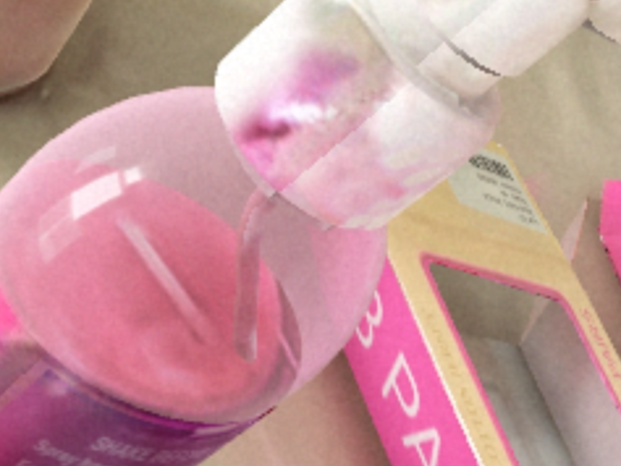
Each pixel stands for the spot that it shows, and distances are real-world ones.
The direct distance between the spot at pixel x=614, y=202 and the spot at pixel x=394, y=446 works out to 24.8 cm.
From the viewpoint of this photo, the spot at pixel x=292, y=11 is 14.9 cm away.
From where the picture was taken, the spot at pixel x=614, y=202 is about 55.8 cm away.
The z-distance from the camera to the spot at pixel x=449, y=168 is 15.3 cm.
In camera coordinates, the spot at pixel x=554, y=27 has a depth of 14.2 cm.
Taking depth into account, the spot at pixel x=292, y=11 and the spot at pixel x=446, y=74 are 1.8 cm apart.
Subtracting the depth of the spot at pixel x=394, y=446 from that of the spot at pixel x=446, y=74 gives -19.6 cm.
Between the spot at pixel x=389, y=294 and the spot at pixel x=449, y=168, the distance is 17.6 cm.
